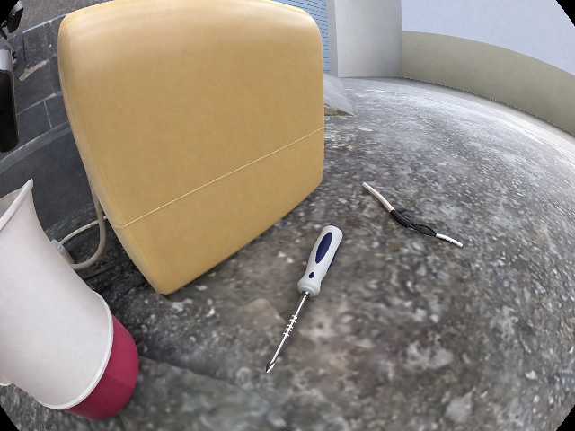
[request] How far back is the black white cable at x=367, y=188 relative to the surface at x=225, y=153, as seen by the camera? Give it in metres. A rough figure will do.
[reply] 0.20 m
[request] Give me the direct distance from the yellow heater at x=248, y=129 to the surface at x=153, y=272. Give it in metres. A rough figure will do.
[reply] 0.20 m
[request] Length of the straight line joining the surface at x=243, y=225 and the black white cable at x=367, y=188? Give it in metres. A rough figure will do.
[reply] 0.26 m
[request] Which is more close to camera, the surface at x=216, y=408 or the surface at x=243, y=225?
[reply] The surface at x=216, y=408
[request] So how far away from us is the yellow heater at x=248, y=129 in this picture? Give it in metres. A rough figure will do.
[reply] 0.26 m
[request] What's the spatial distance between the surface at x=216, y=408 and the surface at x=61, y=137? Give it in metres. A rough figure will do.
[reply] 0.68 m
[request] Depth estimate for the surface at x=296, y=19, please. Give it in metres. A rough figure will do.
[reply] 0.25 m
